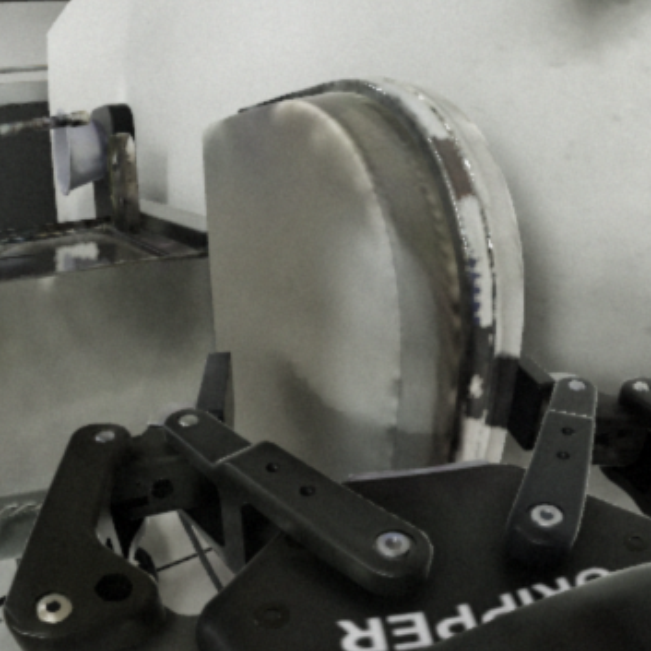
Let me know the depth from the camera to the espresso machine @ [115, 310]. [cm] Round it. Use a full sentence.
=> The estimated depth of the espresso machine @ [115, 310] from the camera is 25 centimetres.
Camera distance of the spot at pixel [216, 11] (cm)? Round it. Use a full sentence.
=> The spot at pixel [216, 11] is at a depth of 27 centimetres.
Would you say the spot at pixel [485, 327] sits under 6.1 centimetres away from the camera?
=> Nope
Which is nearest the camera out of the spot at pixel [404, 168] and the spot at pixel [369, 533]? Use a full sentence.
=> Of the spot at pixel [369, 533] and the spot at pixel [404, 168], the one nearer the lens is the spot at pixel [369, 533].
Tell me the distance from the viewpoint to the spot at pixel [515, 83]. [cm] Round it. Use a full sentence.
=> The spot at pixel [515, 83] appears at a camera distance of 15 centimetres.
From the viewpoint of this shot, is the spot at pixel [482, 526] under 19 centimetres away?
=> Yep
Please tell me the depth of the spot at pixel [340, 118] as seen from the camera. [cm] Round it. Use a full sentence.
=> The spot at pixel [340, 118] appears at a camera distance of 12 centimetres.
